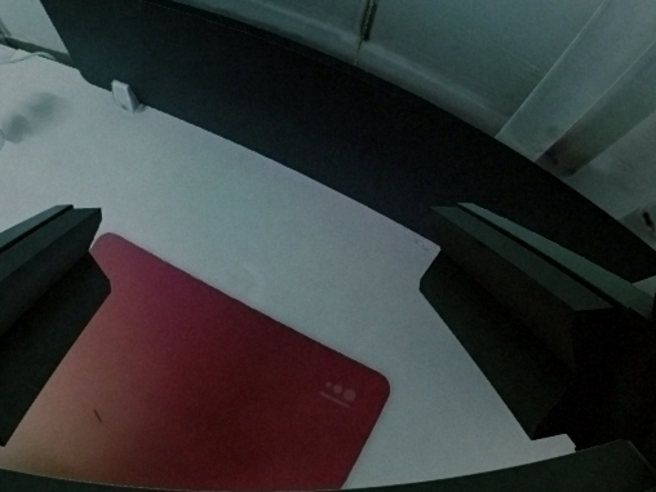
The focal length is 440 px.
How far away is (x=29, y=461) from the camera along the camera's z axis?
17.33 inches

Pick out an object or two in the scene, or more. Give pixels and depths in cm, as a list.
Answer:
- dark grey desk divider (397, 138): 43.8 cm

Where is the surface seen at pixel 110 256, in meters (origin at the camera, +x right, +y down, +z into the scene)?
(-0.291, 0.013, 0.543)

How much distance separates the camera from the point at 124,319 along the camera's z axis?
20.54 inches

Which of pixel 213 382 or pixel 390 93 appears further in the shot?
pixel 213 382

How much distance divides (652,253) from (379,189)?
1.093ft

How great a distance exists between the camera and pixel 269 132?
541mm

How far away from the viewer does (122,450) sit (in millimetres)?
471

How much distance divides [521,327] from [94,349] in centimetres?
55.9

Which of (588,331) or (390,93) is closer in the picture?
(588,331)

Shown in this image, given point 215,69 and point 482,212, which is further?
point 215,69

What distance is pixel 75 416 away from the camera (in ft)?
1.551

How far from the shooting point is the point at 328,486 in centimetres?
49.9

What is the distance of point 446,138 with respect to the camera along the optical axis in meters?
0.400

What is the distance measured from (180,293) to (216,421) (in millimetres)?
170

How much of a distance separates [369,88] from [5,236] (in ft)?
1.194

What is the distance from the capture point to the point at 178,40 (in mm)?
427

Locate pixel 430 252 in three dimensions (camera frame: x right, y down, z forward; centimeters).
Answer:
(14.0, 0.8, 59.5)
